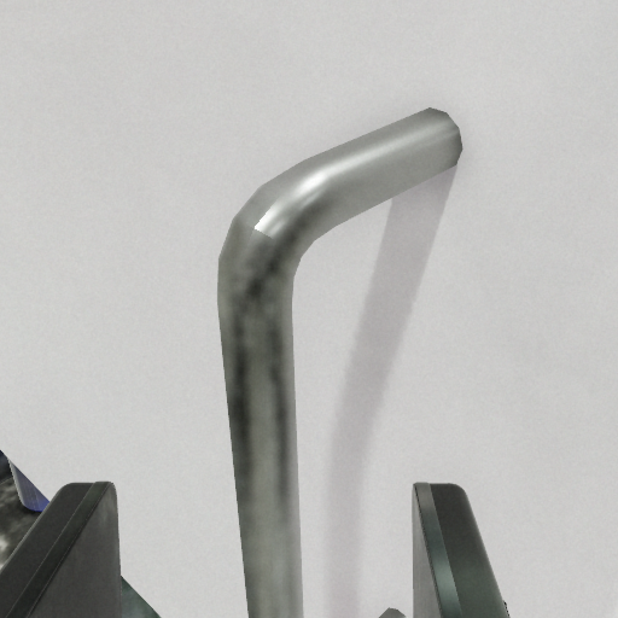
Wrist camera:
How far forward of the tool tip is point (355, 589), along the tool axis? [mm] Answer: 47 mm.
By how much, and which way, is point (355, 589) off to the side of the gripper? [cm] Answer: Right: 1.3 cm.
